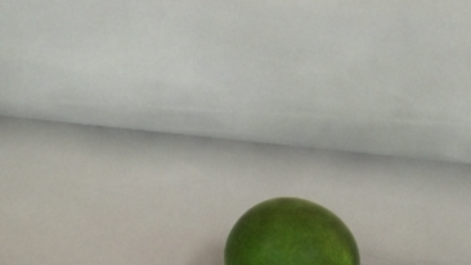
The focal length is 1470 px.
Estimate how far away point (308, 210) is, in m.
0.660
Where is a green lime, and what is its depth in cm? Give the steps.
Position in the image: (296, 242)
Edges: (224, 258), (360, 258)
Size in pixels = 360 - 224 = 136 px
Real size ≈ 6.1 cm
Depth = focal length * real size / size in pixels = 1470 * 6.1 / 136 = 65.9 cm
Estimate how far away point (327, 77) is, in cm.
80.5
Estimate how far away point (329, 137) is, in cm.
82.2
